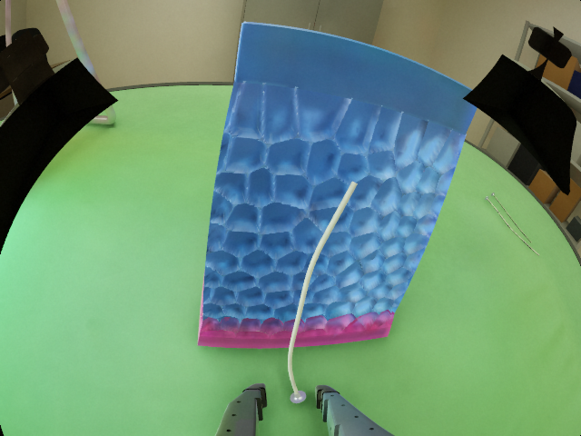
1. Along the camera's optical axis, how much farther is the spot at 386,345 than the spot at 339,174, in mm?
66mm
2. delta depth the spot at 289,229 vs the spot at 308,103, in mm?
22mm
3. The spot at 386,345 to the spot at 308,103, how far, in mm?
162mm
